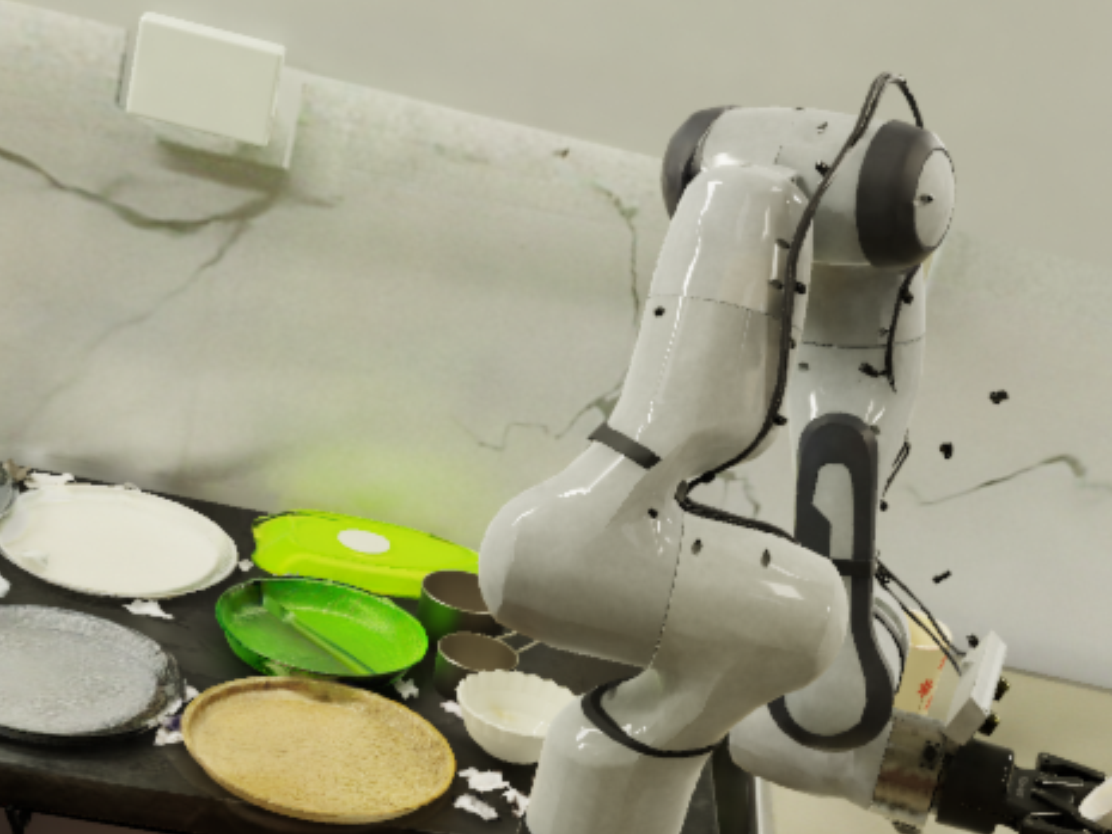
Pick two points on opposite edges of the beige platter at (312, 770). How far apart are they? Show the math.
Physical span ≈ 22.2 cm
Opposite edges: (182, 723), (451, 777)
Apparent span = √((451 − 182)² + (777 − 723)²) = 274 px
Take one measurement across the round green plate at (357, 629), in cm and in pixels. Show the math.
Physical span ≈ 18.7 cm
Opposite edges: (215, 614), (427, 646)
Apparent span = √((427 − 215)² + (646 − 614)²) = 214 px
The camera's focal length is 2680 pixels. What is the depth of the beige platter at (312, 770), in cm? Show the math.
Depth = focal length × physical span / apparent span = 2680 × 22.2 / 274 = 217.1 cm
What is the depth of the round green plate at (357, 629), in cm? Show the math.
Depth = focal length × physical span / apparent span = 2680 × 18.7 / 214 = 234.2 cm
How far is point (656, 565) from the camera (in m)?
1.79
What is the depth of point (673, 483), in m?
1.81
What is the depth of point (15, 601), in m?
2.32
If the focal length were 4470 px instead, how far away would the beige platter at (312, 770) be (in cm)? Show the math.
Depth = focal length × physical span / apparent span = 4470 × 22.2 / 274 = 362.2 cm
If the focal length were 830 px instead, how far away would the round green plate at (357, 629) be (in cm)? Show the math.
Depth = focal length × physical span / apparent span = 830 × 18.7 / 214 = 72.5 cm
